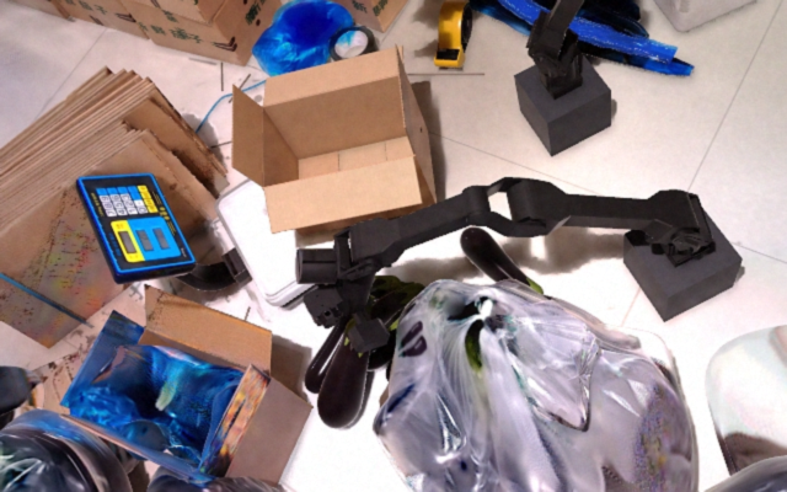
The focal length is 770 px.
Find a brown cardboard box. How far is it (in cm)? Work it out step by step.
Location: (351, 121)
Opposite edges: (236, 170), (425, 123)
Span in pixels = sqrt((425 - 236)^2 + (170 - 123)^2) = 195 px
True span: about 38.2 cm
Distance = focal length * true span / span in pixels = 770 * 38.2 / 195 = 150.8 cm
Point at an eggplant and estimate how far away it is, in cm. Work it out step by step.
Location: (333, 406)
Opposite edges: (328, 368), (364, 380)
Span in pixels = sqrt((364 - 328)^2 + (380 - 368)^2) = 38 px
True span: about 7.2 cm
Distance = focal length * true span / span in pixels = 770 * 7.2 / 38 = 145.9 cm
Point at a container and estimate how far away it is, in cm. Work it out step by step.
Location: (180, 411)
Opposite edges: (89, 350), (301, 432)
Span in pixels = sqrt((301 - 89)^2 + (432 - 350)^2) = 227 px
True span: about 41.3 cm
Distance = focal length * true span / span in pixels = 770 * 41.3 / 227 = 140.1 cm
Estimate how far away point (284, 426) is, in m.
1.425
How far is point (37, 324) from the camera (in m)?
1.653
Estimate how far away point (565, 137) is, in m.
1.576
